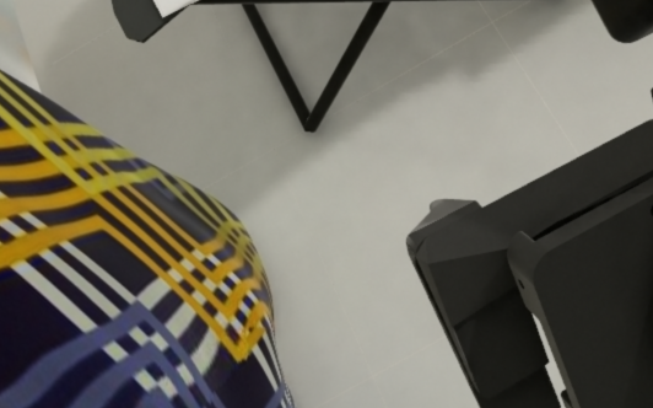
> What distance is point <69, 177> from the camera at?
21 in
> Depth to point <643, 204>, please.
5 in
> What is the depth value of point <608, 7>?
5 in
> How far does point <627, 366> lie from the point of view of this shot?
6 in
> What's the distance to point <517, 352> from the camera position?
7 in
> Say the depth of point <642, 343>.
6 in
